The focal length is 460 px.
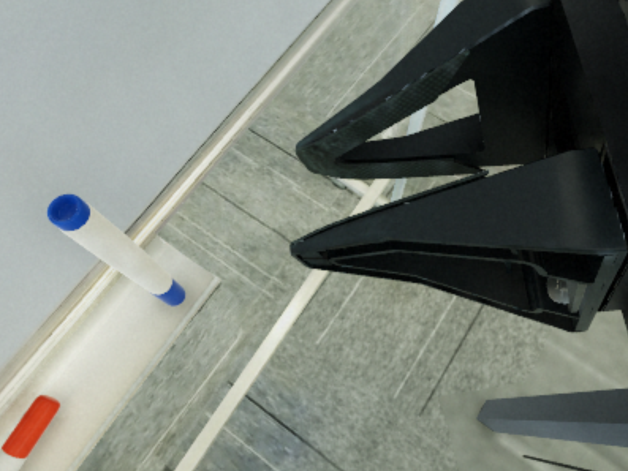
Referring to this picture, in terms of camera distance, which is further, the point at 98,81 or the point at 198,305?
the point at 198,305

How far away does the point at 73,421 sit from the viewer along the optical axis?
20.8 cm

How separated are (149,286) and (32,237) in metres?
0.04

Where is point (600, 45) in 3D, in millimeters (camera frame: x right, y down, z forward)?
(56, -37, 84)

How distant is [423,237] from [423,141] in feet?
0.20

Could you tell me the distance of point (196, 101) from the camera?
20.9 cm

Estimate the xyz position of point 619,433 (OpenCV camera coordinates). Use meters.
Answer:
(0.321, 0.205, 0.462)

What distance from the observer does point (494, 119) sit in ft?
0.42

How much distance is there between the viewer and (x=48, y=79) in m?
0.14

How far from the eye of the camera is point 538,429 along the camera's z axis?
0.65 m

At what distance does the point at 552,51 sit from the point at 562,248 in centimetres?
6.2

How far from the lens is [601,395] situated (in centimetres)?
50.1

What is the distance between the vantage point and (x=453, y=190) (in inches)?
3.77

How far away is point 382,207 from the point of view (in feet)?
0.36

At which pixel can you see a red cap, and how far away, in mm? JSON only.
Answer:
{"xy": [32, 421], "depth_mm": 198}

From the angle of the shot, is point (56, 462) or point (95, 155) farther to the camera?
point (56, 462)
